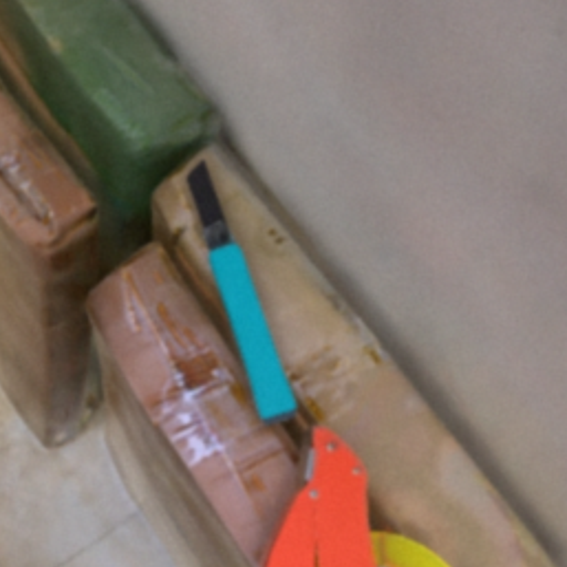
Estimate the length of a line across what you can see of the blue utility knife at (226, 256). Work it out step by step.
True size ≈ 20.7 cm
Endpoints: (196, 165), (281, 421)
Size in pixels = √((281 − 196)² + (421 − 165)²) = 270 px
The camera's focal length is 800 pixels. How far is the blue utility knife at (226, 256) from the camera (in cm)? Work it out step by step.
Distance = focal length × true size ÷ size in pixels = 800 × 20.7 ÷ 270 = 61.3 cm
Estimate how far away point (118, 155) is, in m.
0.62
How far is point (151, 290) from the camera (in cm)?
60.1
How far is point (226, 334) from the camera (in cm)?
65.4
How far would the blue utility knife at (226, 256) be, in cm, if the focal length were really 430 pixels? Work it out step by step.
Distance = focal length × true size ÷ size in pixels = 430 × 20.7 ÷ 270 = 33.0 cm
